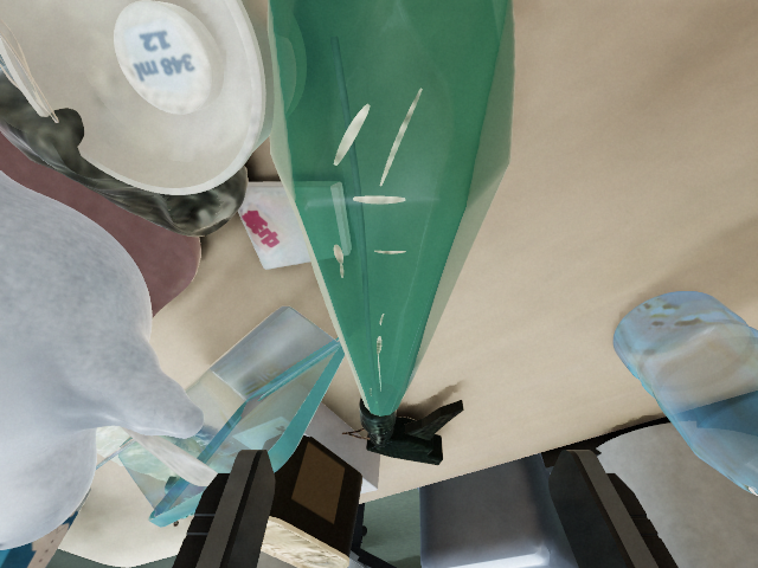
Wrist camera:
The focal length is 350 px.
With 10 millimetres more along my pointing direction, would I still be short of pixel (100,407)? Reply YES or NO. YES
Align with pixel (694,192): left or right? right
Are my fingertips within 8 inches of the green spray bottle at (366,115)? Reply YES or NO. YES
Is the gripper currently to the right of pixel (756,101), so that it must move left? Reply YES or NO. NO
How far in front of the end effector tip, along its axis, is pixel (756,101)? 110 millimetres
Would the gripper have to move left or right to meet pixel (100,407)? left
